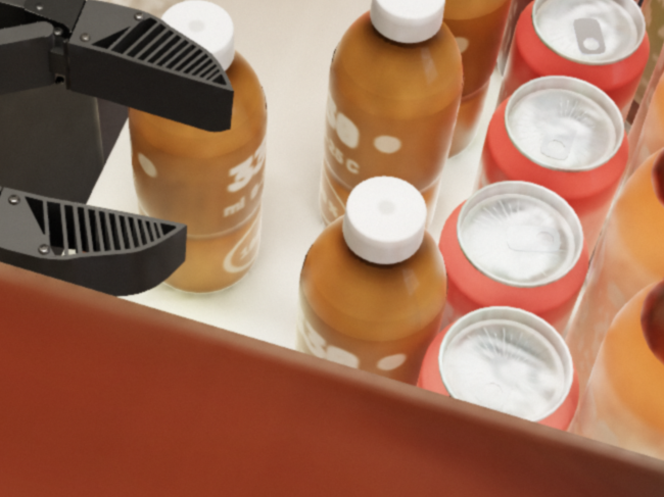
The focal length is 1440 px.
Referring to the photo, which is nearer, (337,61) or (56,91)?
(337,61)

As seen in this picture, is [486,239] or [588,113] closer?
[486,239]

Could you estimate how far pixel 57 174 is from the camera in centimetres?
95.1

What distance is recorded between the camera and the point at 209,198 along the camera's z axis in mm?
645

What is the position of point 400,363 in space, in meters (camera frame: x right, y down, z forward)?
(0.029, 0.048, 0.594)

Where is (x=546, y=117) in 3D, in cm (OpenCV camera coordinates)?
(9.7, -6.0, 65.5)

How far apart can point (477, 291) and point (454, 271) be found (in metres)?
0.014

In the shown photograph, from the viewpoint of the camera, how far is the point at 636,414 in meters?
0.524

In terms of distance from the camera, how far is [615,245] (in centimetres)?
57.6

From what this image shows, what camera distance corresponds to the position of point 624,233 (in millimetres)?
566

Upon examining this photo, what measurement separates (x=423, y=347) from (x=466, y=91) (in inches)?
7.01

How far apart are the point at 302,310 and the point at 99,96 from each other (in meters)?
0.127

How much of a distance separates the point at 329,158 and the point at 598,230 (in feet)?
0.435

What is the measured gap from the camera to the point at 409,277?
56.5 cm

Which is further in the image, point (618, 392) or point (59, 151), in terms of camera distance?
point (59, 151)

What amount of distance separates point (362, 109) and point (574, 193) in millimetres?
102

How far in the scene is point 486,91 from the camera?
29.43 inches

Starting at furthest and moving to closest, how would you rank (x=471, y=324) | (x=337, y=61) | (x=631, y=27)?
1. (x=631, y=27)
2. (x=337, y=61)
3. (x=471, y=324)

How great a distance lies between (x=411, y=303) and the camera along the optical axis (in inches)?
22.39

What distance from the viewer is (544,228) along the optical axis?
0.619 meters

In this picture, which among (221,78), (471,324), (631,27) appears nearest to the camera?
(221,78)

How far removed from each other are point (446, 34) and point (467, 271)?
111 mm

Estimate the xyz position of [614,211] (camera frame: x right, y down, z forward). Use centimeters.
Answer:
(11.4, -1.5, 58.0)
